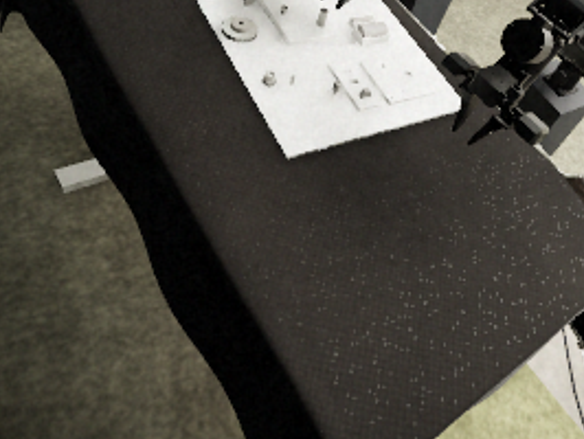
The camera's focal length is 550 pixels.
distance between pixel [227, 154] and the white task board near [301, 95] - 0.18 metres
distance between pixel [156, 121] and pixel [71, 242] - 0.87 metres
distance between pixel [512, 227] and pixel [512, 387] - 0.90 metres
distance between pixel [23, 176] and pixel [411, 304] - 1.30 metres
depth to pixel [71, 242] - 1.63 metres
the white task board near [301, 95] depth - 0.94 metres
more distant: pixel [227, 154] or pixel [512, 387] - Pixel [512, 387]
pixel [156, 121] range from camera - 0.86 metres
